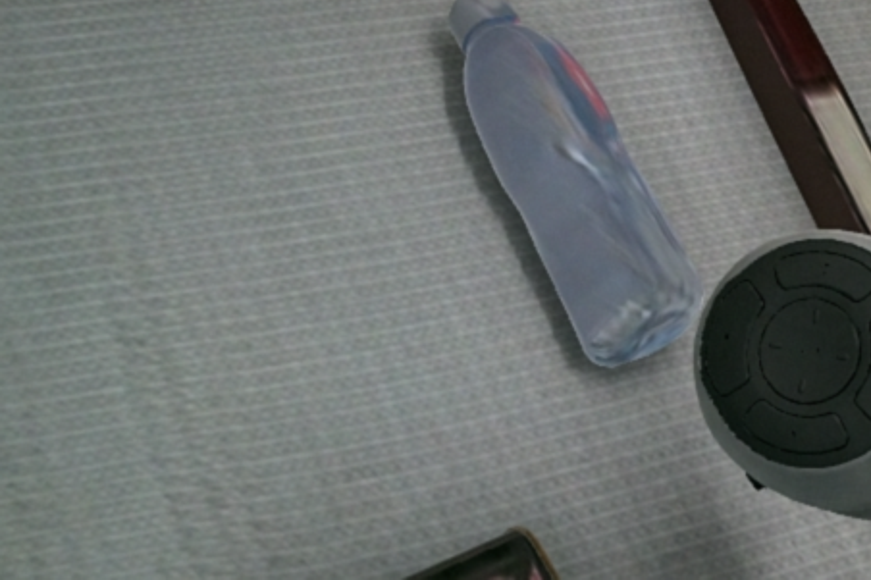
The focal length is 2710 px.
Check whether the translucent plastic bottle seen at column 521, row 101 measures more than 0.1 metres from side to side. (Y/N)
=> N
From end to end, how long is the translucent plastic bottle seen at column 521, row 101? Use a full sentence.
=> The estimated length of the translucent plastic bottle seen at column 521, row 101 is 0.17 metres.
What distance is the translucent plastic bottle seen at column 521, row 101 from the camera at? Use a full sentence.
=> The distance from the camera to the translucent plastic bottle seen at column 521, row 101 is 1.21 metres.
